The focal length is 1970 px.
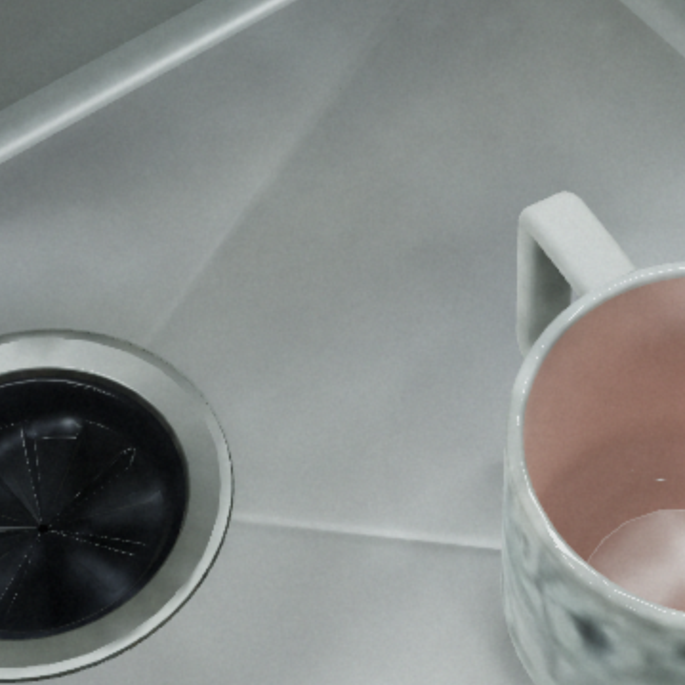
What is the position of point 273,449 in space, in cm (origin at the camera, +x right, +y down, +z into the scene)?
(-2.0, 3.1, 57.4)

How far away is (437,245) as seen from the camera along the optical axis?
0.61 metres

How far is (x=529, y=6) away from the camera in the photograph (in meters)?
0.66

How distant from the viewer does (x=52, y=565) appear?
576mm

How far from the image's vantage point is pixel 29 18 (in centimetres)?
61.0

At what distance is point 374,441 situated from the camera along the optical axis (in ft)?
1.88

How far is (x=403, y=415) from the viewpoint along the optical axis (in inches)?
22.71

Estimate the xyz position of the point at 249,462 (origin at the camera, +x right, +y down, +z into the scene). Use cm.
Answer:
(-2.7, 3.5, 57.2)

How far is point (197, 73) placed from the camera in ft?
2.13

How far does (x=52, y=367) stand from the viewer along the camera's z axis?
59.6cm

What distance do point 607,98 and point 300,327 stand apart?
0.13 meters

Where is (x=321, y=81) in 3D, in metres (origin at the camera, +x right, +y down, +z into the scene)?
(-0.007, -0.085, 0.648)

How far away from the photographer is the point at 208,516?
562 mm

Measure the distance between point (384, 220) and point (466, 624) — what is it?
0.14 metres

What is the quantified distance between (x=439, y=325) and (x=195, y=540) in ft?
0.33

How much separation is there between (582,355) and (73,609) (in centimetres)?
17.0
